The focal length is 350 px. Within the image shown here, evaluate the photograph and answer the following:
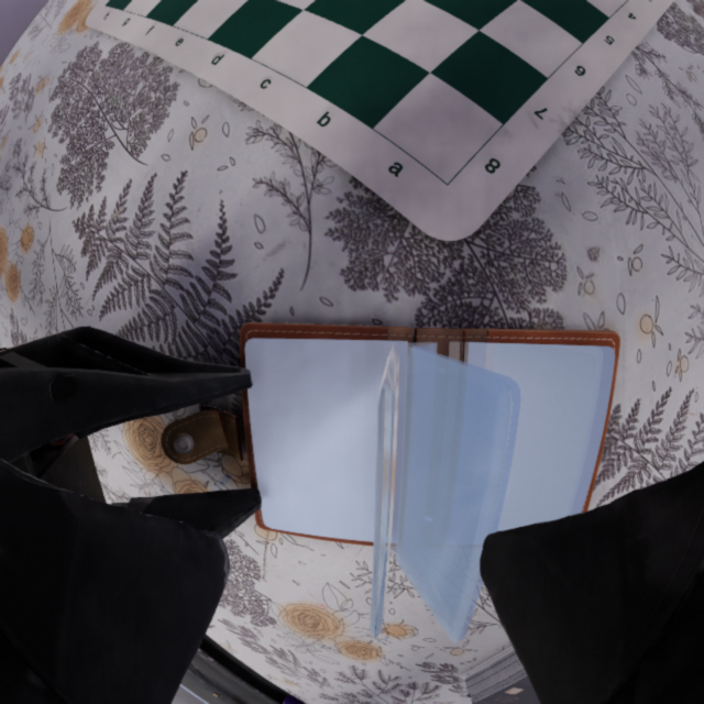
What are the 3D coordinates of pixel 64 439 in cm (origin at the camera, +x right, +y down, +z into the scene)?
(-12.0, 3.6, 10.9)

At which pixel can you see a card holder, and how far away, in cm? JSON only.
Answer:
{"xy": [465, 415], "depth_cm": 8.5}

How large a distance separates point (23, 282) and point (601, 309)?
342 millimetres

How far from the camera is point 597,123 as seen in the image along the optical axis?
0.104 metres

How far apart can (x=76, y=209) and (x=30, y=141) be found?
0.368 feet

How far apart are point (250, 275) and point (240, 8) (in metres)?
0.151

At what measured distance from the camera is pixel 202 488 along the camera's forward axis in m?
0.166

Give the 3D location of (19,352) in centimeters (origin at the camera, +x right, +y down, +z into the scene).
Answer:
(-9.6, 0.0, 7.0)

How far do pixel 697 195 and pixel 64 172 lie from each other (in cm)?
35.6

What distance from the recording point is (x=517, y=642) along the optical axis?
5.0cm

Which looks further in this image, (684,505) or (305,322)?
(305,322)

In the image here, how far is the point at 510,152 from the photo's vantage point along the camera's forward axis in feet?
0.369

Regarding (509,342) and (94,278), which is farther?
(94,278)

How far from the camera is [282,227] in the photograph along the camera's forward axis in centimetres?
13.5

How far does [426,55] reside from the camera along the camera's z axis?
0.358ft

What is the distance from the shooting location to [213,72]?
123 mm

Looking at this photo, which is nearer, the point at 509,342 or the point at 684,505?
the point at 684,505

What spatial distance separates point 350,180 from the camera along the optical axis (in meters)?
0.127
